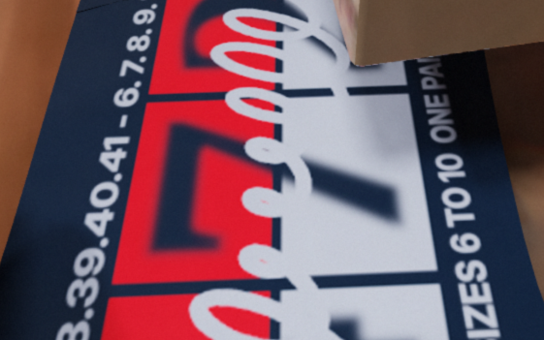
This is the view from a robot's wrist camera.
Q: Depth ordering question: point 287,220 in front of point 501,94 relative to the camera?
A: Yes.
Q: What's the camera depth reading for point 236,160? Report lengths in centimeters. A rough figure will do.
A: Roughly 11 cm.
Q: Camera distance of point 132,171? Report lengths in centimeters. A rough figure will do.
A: The depth is 11 cm.
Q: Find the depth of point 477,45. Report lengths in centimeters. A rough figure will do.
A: 9 cm, roughly.
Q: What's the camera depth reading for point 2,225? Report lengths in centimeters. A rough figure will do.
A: Roughly 13 cm from the viewpoint.
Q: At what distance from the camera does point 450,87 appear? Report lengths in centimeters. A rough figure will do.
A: 13 cm.
